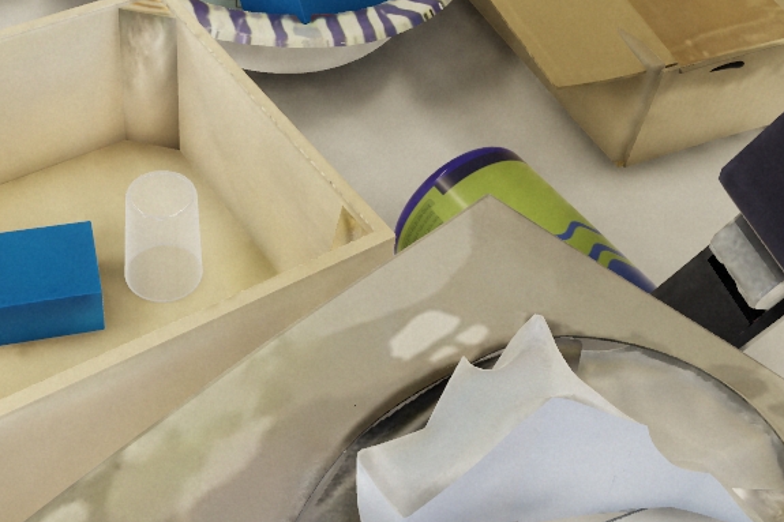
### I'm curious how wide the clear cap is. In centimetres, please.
2.2 cm

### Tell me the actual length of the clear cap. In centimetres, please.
4.1 cm

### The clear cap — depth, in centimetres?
33.2 cm

